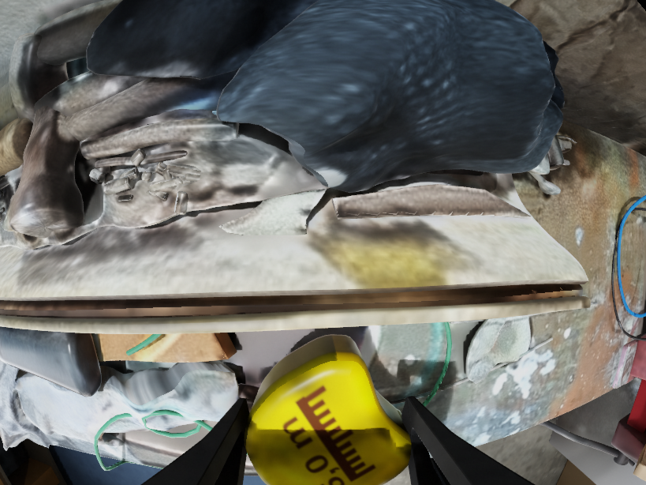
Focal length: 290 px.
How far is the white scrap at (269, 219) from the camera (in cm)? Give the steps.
Physical size ≈ 4.0 cm
Edges: (221, 229), (310, 212)
Size in the image = √((310 − 221)² + (229 − 212)²) = 91 px
Depth = focal length × physical size / size in the image = 290 × 4.0 / 91 = 12.7 cm
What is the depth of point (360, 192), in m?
0.148
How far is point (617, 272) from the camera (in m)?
0.174
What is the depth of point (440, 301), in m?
0.105
